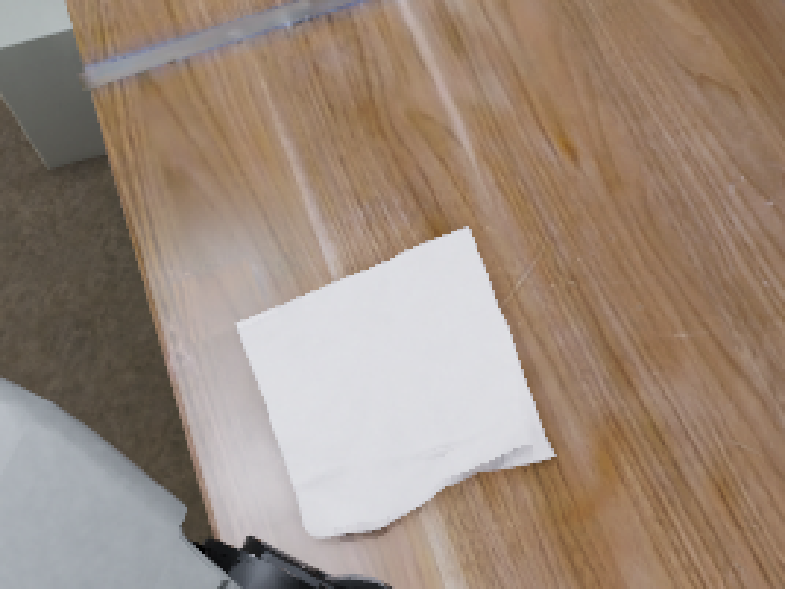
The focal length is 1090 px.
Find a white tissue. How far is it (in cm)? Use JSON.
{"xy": [344, 402], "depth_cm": 60.9}
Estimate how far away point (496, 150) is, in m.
0.681
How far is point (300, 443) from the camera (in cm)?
59.9
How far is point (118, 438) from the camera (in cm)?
152.6
